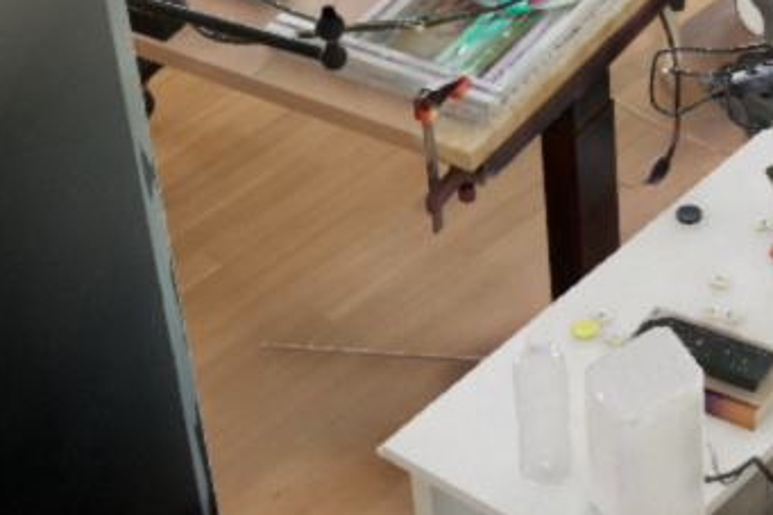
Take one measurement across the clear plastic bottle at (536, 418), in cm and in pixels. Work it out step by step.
Physical span ~ 6.0 cm
Edges: (516, 420), (571, 416)
Span in pixels = sqrt((571 - 516)**2 + (420 - 416)**2) = 55 px
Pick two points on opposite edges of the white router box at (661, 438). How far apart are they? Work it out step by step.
Physical span ~ 12.9 cm
Edges: (587, 438), (704, 438)
Span in pixels = 704 - 587 = 117 px
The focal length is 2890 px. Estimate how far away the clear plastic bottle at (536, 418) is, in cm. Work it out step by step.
Distance from the camera = focal length * physical span / span in pixels = 2890 * 6.0 / 55 = 315.3 cm
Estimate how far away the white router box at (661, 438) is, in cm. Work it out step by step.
Distance from the camera = focal length * physical span / span in pixels = 2890 * 12.9 / 117 = 318.6 cm
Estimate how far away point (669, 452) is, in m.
3.06
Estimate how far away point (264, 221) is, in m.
4.62
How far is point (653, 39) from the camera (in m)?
4.76
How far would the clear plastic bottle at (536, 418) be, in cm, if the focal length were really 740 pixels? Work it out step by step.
Distance from the camera = focal length * physical span / span in pixels = 740 * 6.0 / 55 = 80.7 cm
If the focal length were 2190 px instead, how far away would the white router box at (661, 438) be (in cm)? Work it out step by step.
Distance from the camera = focal length * physical span / span in pixels = 2190 * 12.9 / 117 = 241.5 cm
